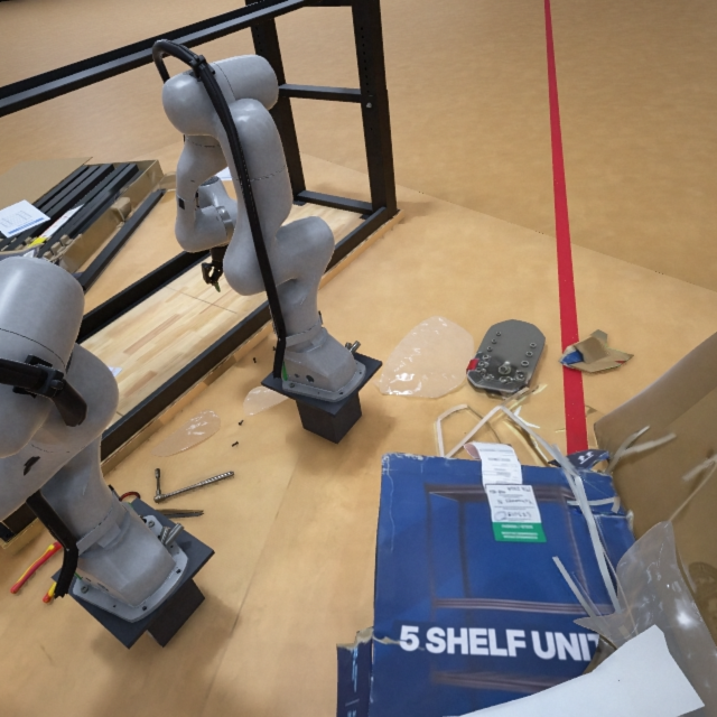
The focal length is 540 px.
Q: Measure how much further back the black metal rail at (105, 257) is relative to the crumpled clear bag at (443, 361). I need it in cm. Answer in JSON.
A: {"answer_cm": 76}
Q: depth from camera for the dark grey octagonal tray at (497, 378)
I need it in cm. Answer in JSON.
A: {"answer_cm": 152}
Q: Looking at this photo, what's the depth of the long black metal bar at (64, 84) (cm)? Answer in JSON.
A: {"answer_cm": 122}
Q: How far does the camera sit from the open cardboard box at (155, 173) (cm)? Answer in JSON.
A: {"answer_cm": 297}
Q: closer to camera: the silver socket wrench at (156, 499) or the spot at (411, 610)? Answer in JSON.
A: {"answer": "spot at (411, 610)"}
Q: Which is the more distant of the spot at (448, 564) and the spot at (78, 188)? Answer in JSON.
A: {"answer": "spot at (78, 188)"}
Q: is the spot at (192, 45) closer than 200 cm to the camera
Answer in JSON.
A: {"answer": true}
